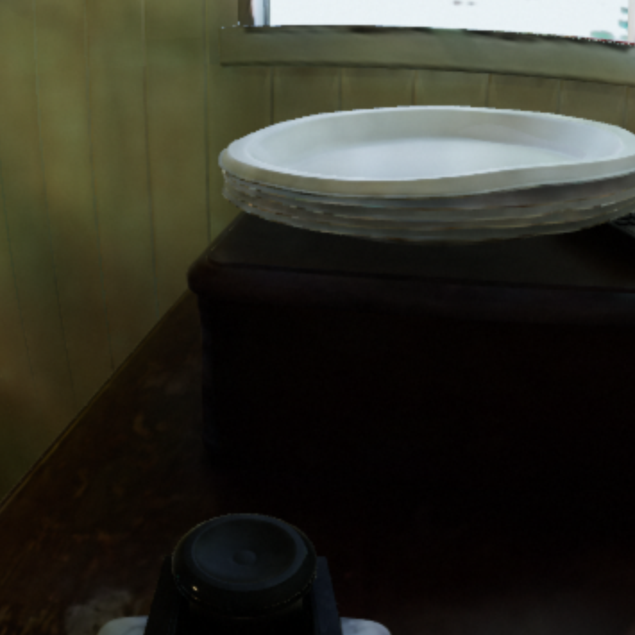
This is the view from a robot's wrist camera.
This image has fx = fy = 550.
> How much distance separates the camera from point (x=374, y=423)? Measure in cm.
The camera is separated from point (x=374, y=423) by 27.5 cm.
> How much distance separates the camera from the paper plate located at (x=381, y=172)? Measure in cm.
The camera is separated from the paper plate located at (x=381, y=172) by 32.4 cm.
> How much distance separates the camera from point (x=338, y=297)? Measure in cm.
The camera is separated from point (x=338, y=297) by 24.1 cm.
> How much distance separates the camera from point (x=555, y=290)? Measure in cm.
The camera is separated from point (x=555, y=290) by 23.6 cm.
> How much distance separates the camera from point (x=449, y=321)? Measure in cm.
The camera is separated from point (x=449, y=321) by 24.4 cm.
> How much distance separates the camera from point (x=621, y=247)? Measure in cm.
The camera is separated from point (x=621, y=247) by 26.9 cm.
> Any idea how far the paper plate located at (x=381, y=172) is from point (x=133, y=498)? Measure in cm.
A string stretched from the paper plate located at (x=381, y=172) to point (x=133, y=498) would measure 23.4 cm.
